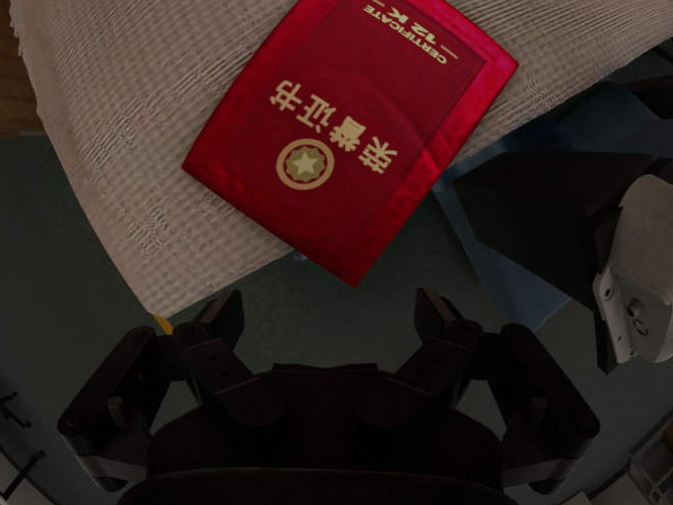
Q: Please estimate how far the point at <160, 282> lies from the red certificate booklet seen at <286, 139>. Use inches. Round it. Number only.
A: 6
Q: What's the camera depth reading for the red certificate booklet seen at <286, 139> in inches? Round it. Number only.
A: 8
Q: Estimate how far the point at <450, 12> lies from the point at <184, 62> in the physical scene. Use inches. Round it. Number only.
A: 8
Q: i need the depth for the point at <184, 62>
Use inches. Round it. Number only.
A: 8
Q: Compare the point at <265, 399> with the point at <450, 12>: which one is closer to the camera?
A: point at <265, 399>
